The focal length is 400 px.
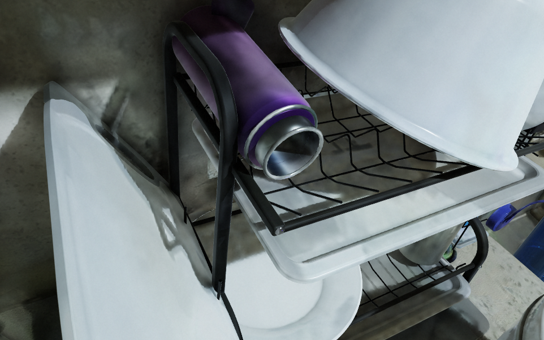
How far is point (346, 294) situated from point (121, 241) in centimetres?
32.9

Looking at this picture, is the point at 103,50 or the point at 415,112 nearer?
the point at 415,112

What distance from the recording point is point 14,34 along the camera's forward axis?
1.180 feet

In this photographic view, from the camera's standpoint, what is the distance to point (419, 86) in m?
0.297

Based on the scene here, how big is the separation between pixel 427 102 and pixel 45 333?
1.824 feet

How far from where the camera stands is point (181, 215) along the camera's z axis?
503 millimetres

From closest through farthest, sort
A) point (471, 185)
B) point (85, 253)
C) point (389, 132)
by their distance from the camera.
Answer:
point (85, 253)
point (471, 185)
point (389, 132)

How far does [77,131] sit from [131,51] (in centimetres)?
11.0

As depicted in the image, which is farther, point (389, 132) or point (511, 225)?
point (511, 225)

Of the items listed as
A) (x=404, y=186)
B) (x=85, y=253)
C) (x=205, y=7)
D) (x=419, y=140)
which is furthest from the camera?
(x=205, y=7)

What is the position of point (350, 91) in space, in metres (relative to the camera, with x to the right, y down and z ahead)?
(0.061, -0.060, 0.306)

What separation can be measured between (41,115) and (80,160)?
0.129 meters

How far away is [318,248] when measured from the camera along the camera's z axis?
36.0 centimetres

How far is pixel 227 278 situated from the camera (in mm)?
556

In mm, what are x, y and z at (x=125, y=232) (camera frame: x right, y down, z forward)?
(-120, 51, 324)

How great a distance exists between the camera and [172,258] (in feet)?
1.255

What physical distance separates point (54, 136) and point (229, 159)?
140mm

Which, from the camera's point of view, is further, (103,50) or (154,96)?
(154,96)

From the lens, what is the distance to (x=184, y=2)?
0.414 metres

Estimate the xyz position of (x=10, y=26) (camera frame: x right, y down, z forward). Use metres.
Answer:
(-0.235, -0.129, 0.354)

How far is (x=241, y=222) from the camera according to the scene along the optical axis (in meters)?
0.630

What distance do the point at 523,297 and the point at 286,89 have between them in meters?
0.624

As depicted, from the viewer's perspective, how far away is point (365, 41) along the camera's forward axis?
30.8cm
